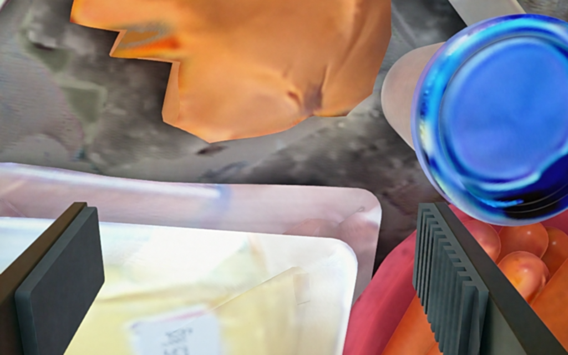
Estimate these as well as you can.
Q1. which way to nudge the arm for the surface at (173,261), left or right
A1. I'd say left.

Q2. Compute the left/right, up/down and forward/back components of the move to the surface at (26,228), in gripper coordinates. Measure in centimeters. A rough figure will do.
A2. It's 10 cm left, 4 cm down and 9 cm forward.

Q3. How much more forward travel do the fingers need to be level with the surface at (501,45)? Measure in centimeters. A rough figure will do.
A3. 6 cm ahead.

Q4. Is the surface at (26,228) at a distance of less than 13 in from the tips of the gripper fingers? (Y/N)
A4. Y

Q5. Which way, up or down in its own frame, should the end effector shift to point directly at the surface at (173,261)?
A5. You'd move down.

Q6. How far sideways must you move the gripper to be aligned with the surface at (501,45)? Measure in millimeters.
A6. That's 80 mm right.

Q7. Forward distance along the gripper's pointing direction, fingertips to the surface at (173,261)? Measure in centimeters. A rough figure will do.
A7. Around 10 cm to go.

